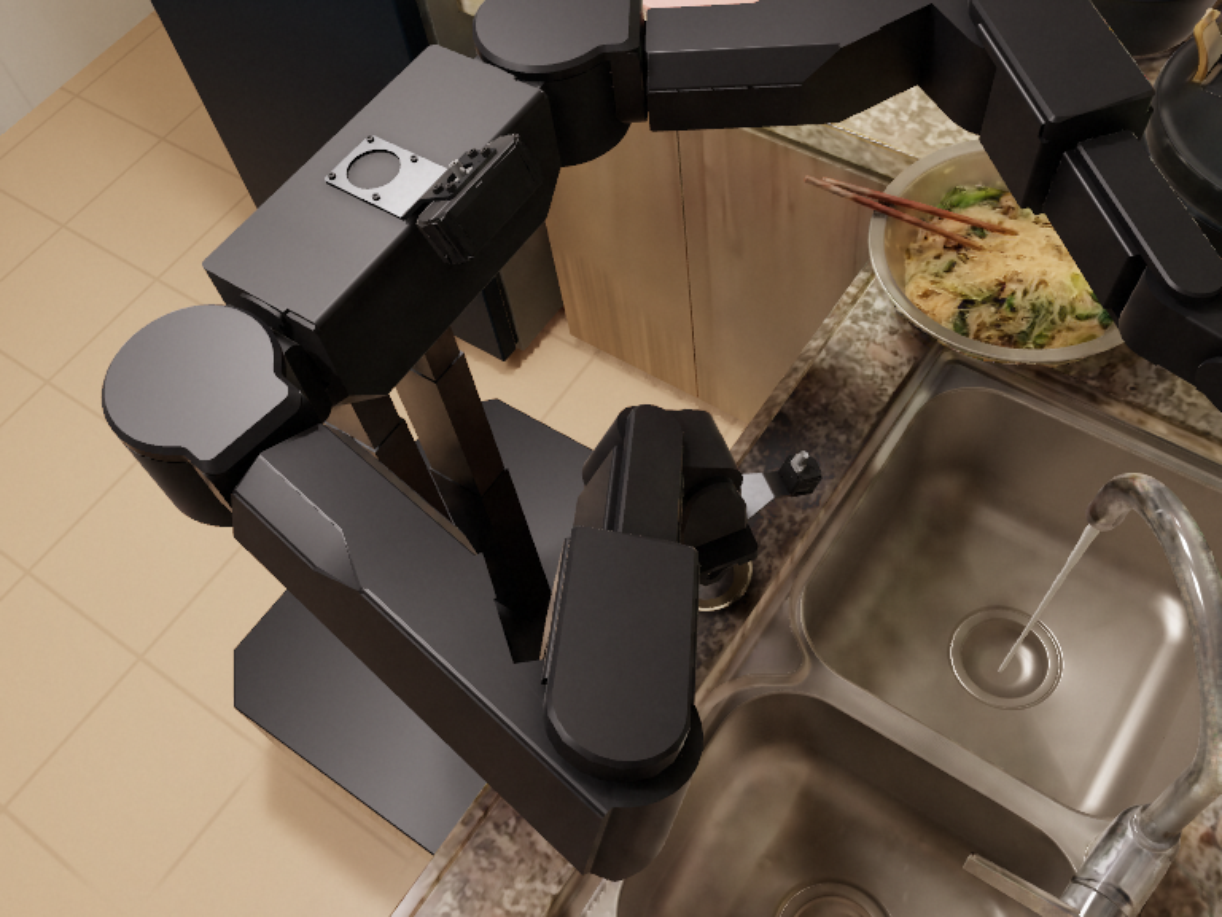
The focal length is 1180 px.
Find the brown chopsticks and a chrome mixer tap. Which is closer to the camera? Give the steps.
Brown chopsticks: pixel (874, 195), depth ≈ 117.3 cm
Chrome mixer tap: pixel (1144, 828), depth ≈ 82.5 cm
Comparison: 82.5 < 117.3
Answer: chrome mixer tap
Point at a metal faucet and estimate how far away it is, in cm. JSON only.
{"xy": [1076, 901], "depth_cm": 82.7}
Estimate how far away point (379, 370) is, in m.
0.86
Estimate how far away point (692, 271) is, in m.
1.79
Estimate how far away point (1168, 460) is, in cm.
111.7
